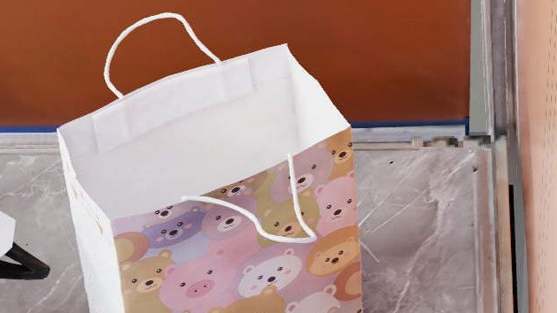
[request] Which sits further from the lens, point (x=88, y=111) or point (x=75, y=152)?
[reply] Point (x=88, y=111)
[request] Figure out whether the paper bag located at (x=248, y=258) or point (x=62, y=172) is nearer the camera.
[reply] The paper bag located at (x=248, y=258)
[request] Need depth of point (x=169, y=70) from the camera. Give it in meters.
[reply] 2.19 meters
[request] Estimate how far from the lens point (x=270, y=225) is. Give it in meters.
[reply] 1.85 meters
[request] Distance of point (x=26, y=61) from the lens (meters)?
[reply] 2.19 meters
